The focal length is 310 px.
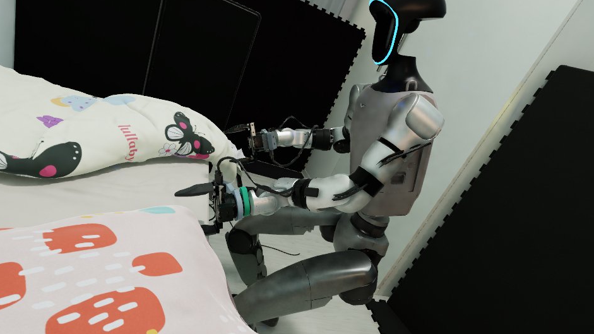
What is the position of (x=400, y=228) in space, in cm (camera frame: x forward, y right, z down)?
(151.5, 49.0, 30.3)

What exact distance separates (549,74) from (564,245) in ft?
1.99

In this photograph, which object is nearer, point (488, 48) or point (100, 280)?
point (100, 280)

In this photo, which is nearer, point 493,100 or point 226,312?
point 226,312

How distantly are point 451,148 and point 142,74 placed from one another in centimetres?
149.5

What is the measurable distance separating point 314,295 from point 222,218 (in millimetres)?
265

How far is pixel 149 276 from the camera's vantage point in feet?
1.08

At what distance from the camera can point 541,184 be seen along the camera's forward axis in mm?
1118

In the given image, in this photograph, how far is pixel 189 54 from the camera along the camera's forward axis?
61.21 inches

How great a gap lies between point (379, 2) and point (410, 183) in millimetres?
365

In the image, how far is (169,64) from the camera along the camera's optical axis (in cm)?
155.0

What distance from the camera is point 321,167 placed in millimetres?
2427

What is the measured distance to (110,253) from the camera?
32.7 cm

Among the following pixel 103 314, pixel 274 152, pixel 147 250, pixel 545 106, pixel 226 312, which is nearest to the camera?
pixel 103 314

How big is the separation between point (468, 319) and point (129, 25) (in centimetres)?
192.2

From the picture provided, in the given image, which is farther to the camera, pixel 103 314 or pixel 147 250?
pixel 147 250

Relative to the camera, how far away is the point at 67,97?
0.93 metres

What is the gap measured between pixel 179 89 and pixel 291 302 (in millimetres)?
1329

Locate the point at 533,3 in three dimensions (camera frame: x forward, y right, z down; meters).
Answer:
(1.248, 0.868, -0.600)

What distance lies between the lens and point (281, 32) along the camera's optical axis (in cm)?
215.3

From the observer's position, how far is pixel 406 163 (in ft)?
2.18

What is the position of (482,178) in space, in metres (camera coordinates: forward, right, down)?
(1.270, 0.721, 0.050)

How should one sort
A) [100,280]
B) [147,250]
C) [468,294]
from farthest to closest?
[468,294]
[147,250]
[100,280]
